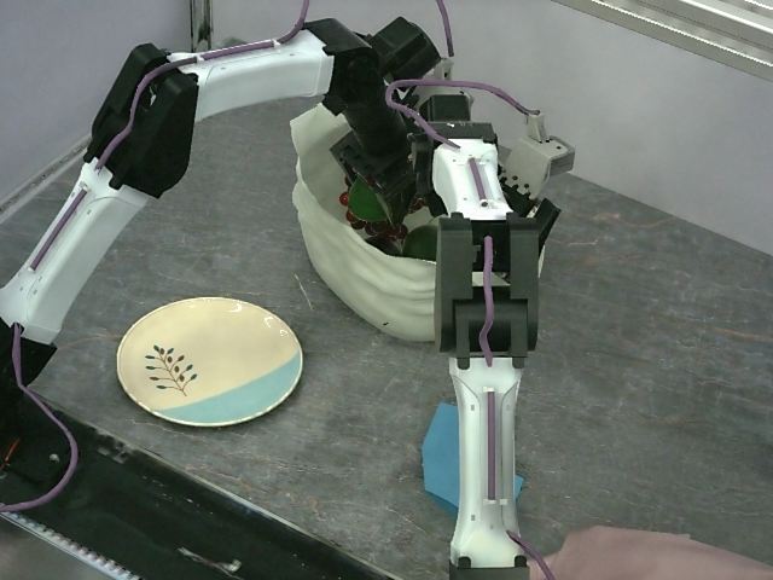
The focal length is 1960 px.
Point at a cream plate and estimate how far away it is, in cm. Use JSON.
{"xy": [176, 380], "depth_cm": 220.4}
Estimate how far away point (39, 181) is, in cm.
254.2
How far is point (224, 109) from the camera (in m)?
2.027
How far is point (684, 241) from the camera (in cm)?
244.2
